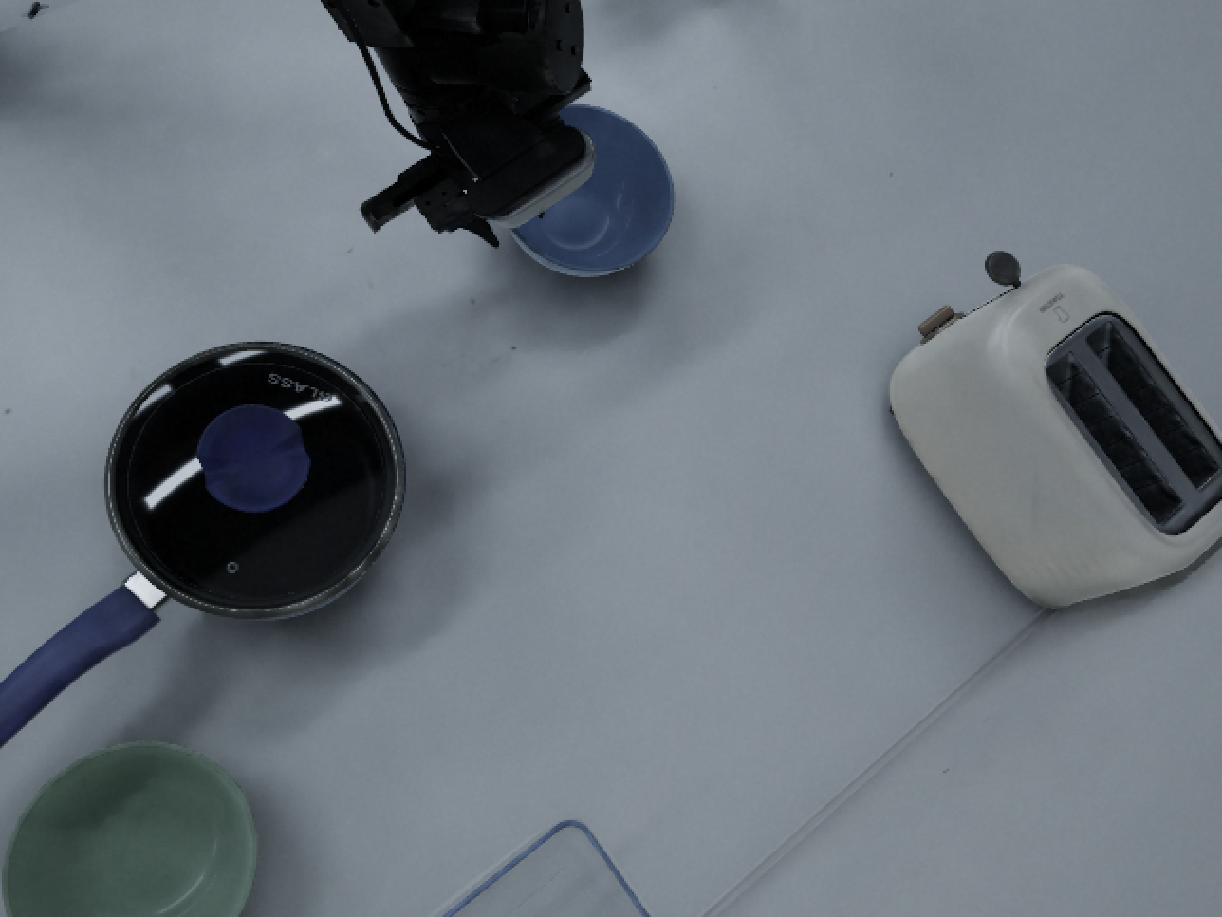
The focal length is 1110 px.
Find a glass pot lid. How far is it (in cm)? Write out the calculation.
Pixel: (253, 498)
Opposite edges: (104, 481), (403, 481)
Size in pixels = 403 - 104 = 299 px
Physical size ≈ 17.0 cm
Distance = focal length · physical size / size in pixels = 1110 · 17.0 / 299 = 63.1 cm
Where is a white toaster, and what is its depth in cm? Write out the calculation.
Pixel: (1004, 416)
Opposite edges: (969, 312), (1166, 574)
Size in pixels = √((1166 - 969)² + (574 - 312)²) = 328 px
Physical size ≈ 22.1 cm
Distance = focal length · physical size / size in pixels = 1110 · 22.1 / 328 = 74.8 cm
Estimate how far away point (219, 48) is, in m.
0.83
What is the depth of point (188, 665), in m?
0.72
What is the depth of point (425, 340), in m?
0.81
